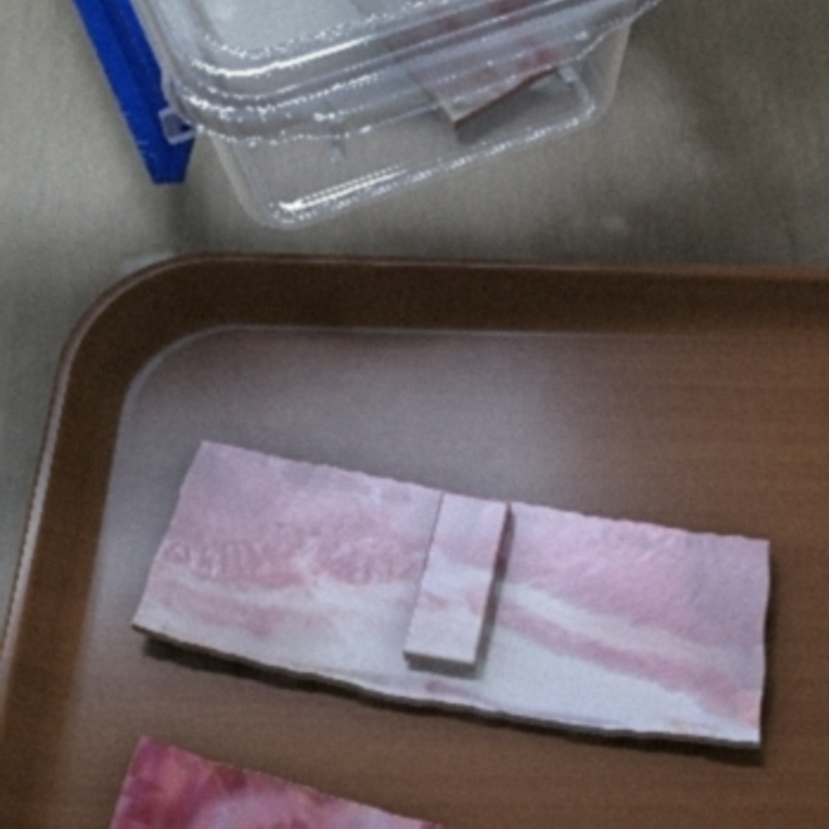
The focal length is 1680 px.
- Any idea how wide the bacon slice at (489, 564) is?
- 5.4 cm
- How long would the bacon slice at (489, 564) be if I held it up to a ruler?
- 15.2 cm
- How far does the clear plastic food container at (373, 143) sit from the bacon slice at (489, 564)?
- 12.3 cm
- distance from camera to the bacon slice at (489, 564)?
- 41.7 cm
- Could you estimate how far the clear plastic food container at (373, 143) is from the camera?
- 45.8 cm
